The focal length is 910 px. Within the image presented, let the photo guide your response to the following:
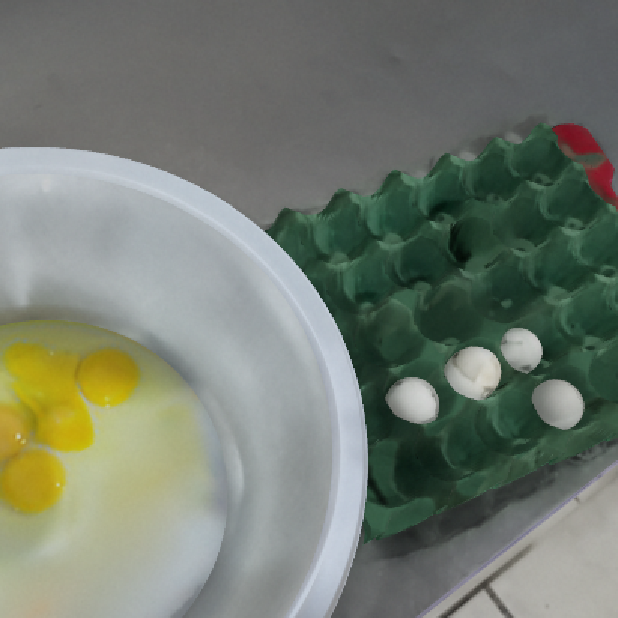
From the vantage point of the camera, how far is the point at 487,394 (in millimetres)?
710

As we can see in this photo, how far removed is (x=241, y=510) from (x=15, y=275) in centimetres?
24.2

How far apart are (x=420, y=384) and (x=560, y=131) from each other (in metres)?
0.34

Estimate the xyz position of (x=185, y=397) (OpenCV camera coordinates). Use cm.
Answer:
(-9.5, 6.8, 69.2)

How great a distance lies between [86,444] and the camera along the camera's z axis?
2.166ft

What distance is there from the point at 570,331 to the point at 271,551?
340 millimetres

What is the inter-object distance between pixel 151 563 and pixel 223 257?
0.22 meters

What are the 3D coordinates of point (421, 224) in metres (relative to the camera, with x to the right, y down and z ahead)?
(0.091, -0.069, 0.750)

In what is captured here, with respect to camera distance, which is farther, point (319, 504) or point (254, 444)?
point (254, 444)

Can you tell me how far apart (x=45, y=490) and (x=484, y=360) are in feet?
1.12

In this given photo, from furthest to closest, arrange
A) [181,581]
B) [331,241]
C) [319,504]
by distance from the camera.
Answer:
[331,241]
[181,581]
[319,504]

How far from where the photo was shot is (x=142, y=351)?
0.70m

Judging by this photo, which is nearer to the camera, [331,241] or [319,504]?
[319,504]

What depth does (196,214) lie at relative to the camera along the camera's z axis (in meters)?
0.60

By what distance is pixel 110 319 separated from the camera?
700 millimetres

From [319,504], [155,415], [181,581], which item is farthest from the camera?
[155,415]

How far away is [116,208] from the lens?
24.56 inches

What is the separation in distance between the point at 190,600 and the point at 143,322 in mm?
210

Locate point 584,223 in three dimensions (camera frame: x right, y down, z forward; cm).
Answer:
(23.7, -7.4, 81.3)

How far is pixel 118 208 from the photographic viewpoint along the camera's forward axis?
62.3cm

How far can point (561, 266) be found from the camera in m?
0.78

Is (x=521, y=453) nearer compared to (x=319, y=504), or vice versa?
(x=319, y=504)

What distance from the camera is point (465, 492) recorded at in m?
0.69
